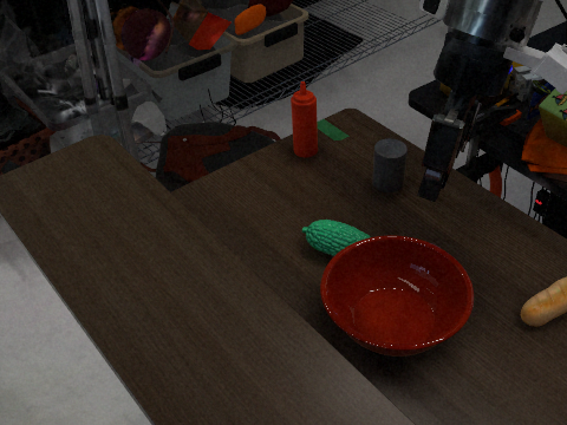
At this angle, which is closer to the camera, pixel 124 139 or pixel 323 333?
pixel 323 333

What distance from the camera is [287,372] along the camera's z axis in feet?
1.82

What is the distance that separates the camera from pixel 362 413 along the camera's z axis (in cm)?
52.2

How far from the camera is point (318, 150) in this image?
995mm

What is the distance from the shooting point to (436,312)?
75.1 cm

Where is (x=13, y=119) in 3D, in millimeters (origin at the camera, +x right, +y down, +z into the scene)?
(-732, -252, 1894)

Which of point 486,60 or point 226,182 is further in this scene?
point 226,182

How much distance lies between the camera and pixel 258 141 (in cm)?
200.9

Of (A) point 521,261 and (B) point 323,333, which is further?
(A) point 521,261

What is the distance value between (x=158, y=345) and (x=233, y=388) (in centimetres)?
8.0

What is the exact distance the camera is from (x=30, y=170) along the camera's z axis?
0.77 metres

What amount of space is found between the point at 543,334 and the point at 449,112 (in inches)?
10.31

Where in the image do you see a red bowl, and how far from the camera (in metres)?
(416,300), 0.769 metres

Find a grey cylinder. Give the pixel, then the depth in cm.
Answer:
[390, 150], 88.8 cm

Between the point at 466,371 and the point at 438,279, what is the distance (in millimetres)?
109

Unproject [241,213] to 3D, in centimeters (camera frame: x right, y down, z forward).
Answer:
(-5.5, 0.1, 89.9)

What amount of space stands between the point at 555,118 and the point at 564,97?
1.18 inches

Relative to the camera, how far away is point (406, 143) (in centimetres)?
100.0

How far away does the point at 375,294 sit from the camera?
0.78m
